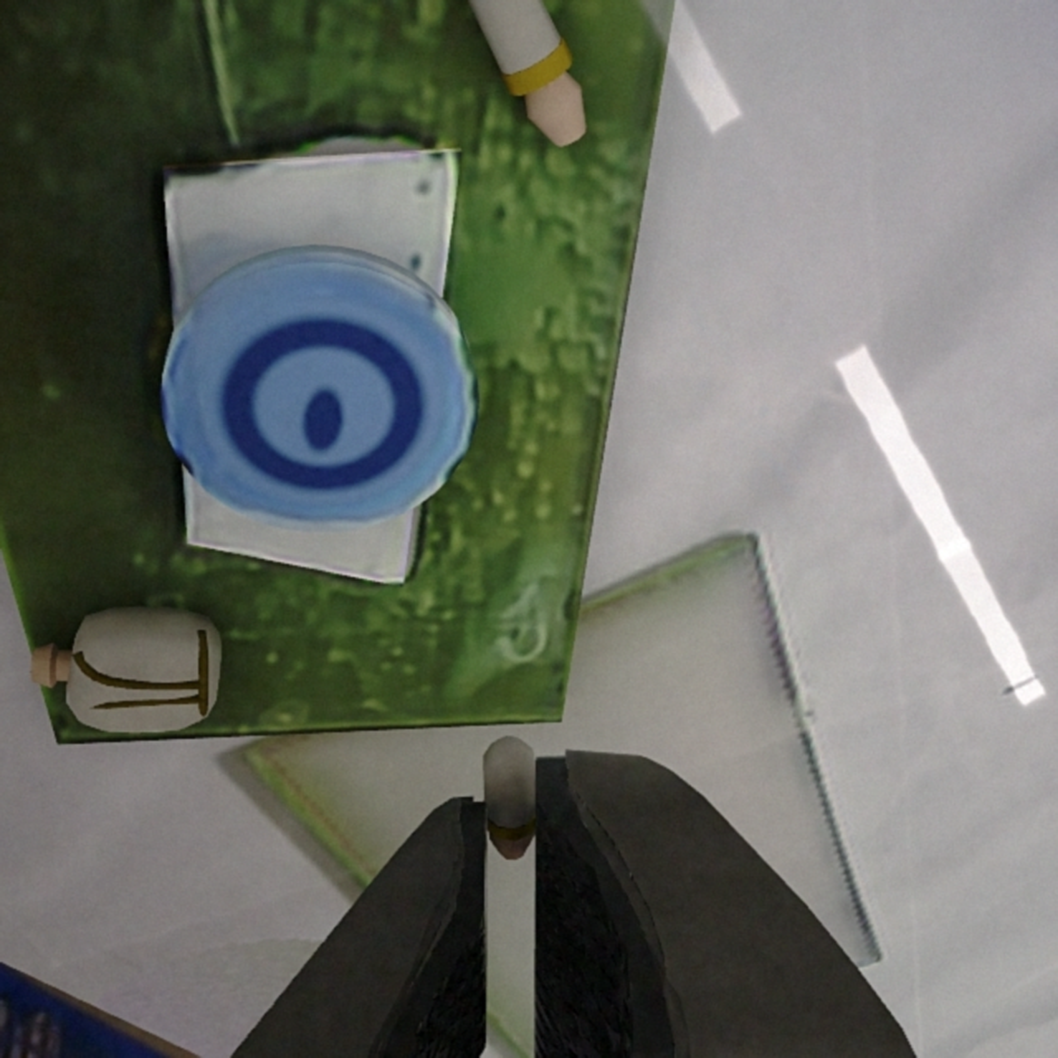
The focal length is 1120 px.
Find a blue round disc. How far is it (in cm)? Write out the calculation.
Location: (295, 392)
Endpoints: (162, 388), (477, 388)
Span in the image = 477 − 162 = 315 px
Physical span ≈ 2.9 cm
Depth = focal length × physical span / span in the image = 1120 × 2.9 / 315 = 10.3 cm
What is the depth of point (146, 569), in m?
0.120
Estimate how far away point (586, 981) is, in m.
0.087
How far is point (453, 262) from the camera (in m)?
0.106
